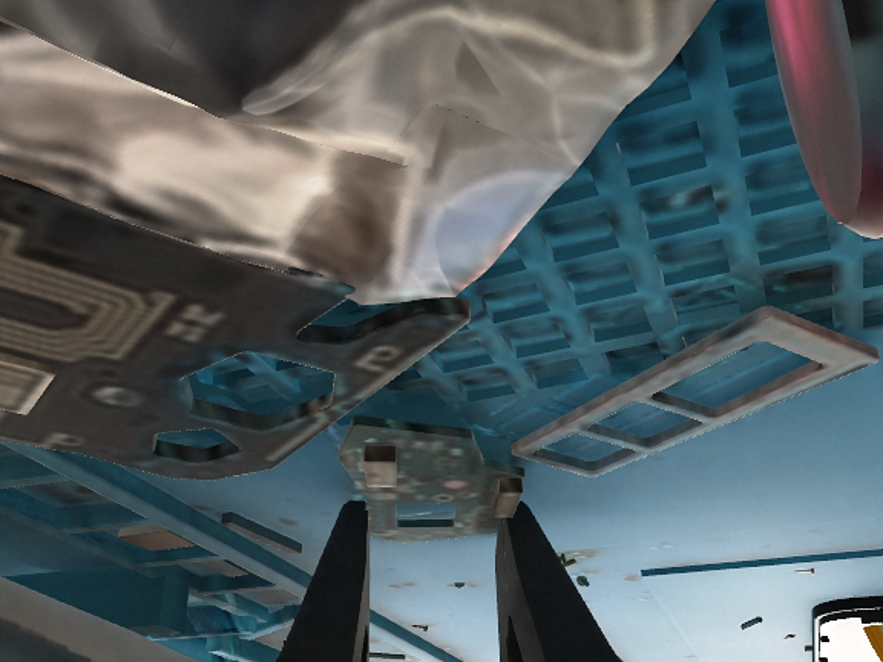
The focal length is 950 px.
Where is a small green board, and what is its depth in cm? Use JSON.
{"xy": [410, 457], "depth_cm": 10.9}
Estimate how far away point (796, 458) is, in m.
0.120
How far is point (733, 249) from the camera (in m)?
0.080
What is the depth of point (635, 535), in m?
0.148
